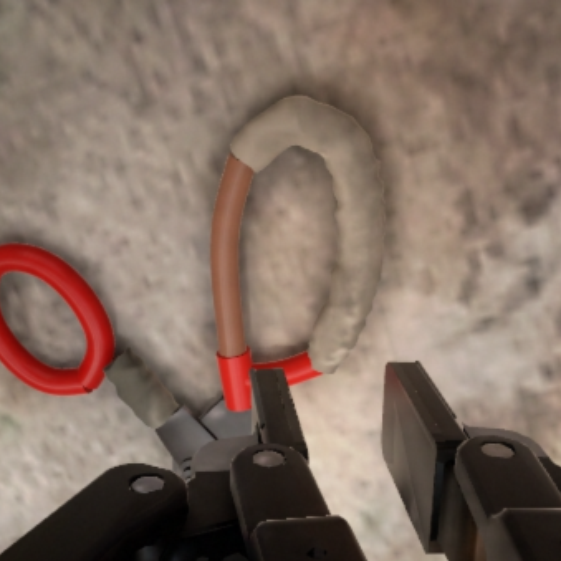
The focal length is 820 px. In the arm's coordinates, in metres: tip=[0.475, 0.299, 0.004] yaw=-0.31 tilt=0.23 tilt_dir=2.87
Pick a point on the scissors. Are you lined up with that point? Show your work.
Scissors: pixel (336, 313)
Spot straight below the gripper: (347, 305)
Offset right in the image ~ -0.003 m
Offset up in the image ~ -0.003 m
Image right, in the arm's axes = (cos(yaw), sin(yaw)) = (cos(-0.31), sin(-0.31)) = (0.952, -0.305)
Image up, in the arm's axes = (-sin(yaw), cos(yaw)) = (0.305, 0.952)
Move = offset right * image right + offset up * image up = -0.003 * (0.952, -0.305) + (-0.003) * (0.305, 0.952) = (-0.004, -0.002) m
Target = tip + move = (0.475, 0.299) + (-0.004, -0.002) = (0.471, 0.297) m
Distance to move = sqrt((-0.004)**2 + (-0.002)**2) = 0.004 m
Lined up (within 0.02 m)? 0.004 < 0.02, so yes
